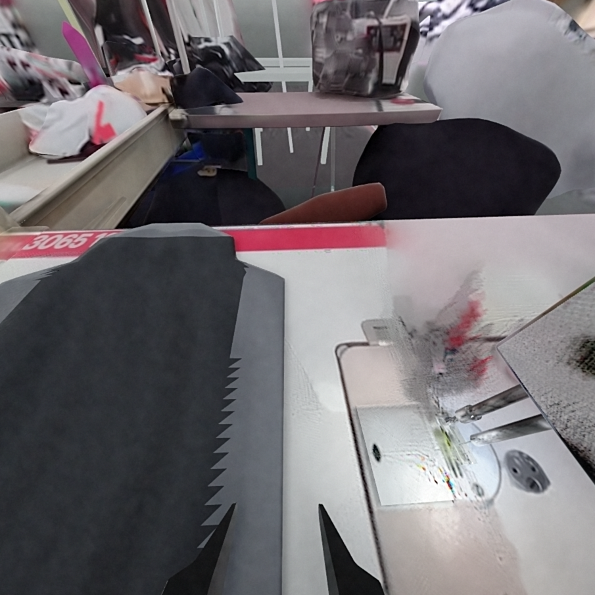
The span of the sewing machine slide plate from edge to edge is 5.4 cm.
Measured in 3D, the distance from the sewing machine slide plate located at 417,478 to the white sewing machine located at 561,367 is 11.8 cm.
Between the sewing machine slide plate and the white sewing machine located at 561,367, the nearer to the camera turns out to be the white sewing machine.
